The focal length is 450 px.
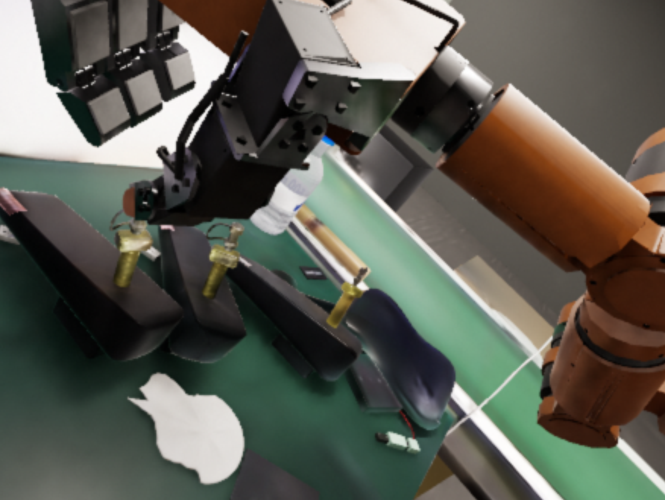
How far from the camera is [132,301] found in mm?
337

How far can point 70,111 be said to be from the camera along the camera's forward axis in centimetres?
28.0

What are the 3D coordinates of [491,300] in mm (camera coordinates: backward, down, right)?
(-1258, 140, 434)

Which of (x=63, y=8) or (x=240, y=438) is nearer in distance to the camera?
(x=63, y=8)

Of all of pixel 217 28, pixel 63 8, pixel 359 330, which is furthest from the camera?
pixel 359 330

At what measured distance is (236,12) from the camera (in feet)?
0.615

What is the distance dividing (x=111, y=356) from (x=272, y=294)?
0.652 ft

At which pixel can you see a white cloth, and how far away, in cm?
(219, 438), 36.8 cm

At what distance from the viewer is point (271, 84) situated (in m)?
0.158

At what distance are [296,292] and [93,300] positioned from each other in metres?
0.247

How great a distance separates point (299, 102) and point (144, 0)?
20.1 centimetres

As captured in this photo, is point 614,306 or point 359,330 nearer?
point 614,306

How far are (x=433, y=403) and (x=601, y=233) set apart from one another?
17.97 inches

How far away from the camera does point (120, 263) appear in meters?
0.336

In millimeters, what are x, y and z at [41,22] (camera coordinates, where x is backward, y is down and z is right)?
(-242, -124, -159)

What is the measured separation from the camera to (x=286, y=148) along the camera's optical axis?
167 mm

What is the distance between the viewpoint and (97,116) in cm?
27.7

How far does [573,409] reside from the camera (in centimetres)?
39.0
